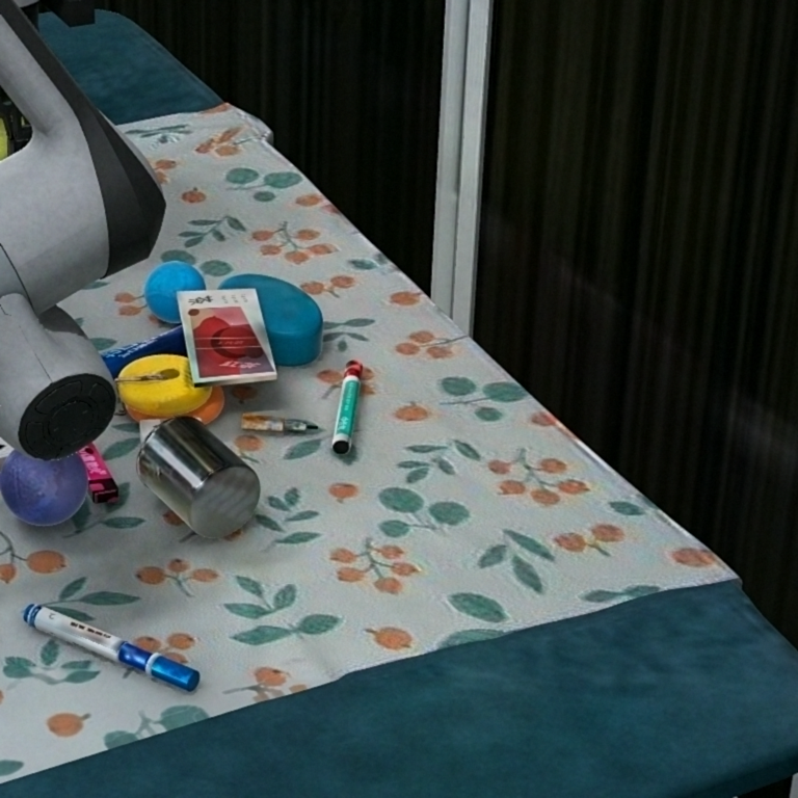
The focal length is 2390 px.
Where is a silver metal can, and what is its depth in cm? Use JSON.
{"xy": [171, 461], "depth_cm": 177.3}
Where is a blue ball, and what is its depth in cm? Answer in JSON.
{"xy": [164, 302], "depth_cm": 203.3}
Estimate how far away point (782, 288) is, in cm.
216.2
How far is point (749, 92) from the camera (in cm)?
212.4
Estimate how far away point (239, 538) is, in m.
1.786
